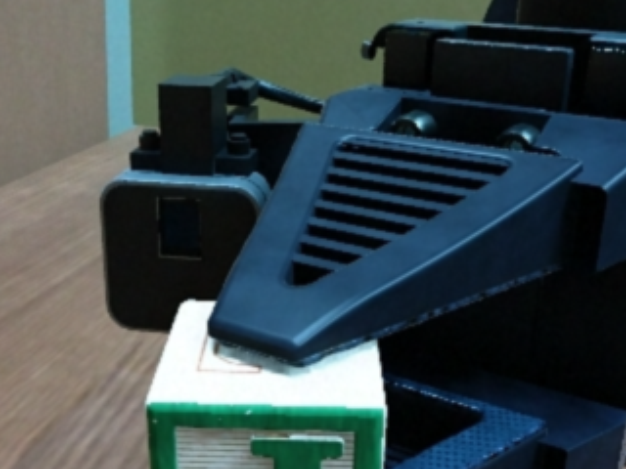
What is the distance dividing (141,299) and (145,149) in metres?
0.039

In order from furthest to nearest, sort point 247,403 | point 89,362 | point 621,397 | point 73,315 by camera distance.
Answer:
point 73,315
point 89,362
point 621,397
point 247,403

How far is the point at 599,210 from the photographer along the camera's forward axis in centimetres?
15.4

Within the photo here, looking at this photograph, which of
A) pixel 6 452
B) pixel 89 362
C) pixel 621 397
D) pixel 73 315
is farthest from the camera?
pixel 73 315

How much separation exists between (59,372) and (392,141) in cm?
35.6

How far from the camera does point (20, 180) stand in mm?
781

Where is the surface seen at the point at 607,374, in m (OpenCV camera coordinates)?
(0.058, 0.028, 0.164)

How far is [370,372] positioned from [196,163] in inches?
4.34

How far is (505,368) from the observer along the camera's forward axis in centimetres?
17.5

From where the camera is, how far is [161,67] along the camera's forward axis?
98.5cm

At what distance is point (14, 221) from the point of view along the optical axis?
67.5 cm

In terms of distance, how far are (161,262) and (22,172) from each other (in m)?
0.634

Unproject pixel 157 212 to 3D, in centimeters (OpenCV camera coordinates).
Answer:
(-3.9, -0.6, 20.4)

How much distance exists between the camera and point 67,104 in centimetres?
85.0

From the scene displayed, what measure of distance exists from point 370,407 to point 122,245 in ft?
0.401

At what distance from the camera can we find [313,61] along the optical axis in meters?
0.934

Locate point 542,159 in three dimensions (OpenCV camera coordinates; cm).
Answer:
(3.8, -1.2, 13.8)

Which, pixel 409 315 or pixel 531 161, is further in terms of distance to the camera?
pixel 531 161

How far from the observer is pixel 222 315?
111 mm

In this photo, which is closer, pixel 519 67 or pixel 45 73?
pixel 519 67

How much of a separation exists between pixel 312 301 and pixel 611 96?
7.7 centimetres

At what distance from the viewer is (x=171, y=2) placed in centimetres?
95.5

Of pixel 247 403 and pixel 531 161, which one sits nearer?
pixel 247 403
